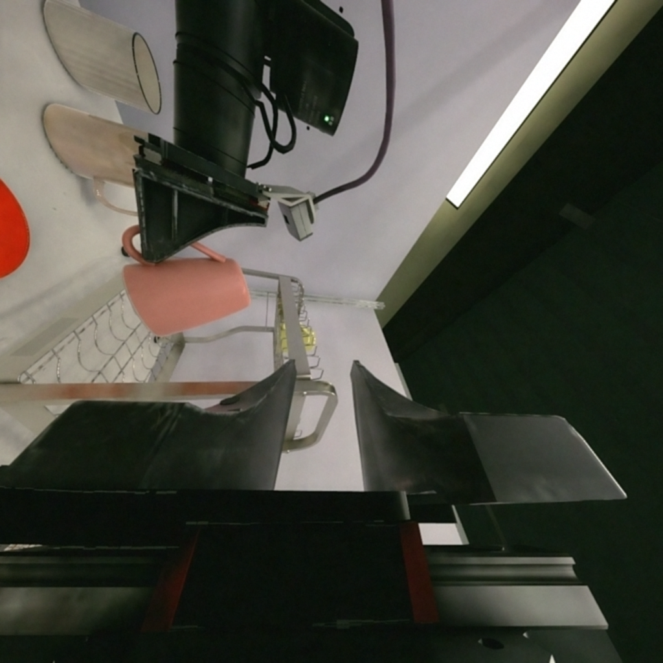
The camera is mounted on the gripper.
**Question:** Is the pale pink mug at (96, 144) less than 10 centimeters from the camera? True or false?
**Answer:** false

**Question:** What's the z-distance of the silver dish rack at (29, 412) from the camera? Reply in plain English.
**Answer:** Maybe 21.1 centimeters.

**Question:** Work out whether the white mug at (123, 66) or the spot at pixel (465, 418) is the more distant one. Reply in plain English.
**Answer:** The white mug at (123, 66) is farther.

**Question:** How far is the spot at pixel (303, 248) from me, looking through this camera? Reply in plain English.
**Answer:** About 80.6 centimeters.

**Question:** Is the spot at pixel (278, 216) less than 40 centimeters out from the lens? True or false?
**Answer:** false

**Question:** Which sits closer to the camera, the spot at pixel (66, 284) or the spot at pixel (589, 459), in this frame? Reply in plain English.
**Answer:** The spot at pixel (589, 459) is the nearer one.

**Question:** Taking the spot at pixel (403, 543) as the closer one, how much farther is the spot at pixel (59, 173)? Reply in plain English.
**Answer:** Approximately 27.1 centimeters.

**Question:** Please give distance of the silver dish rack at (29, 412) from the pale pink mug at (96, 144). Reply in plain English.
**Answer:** The distance is about 37.3 centimeters.

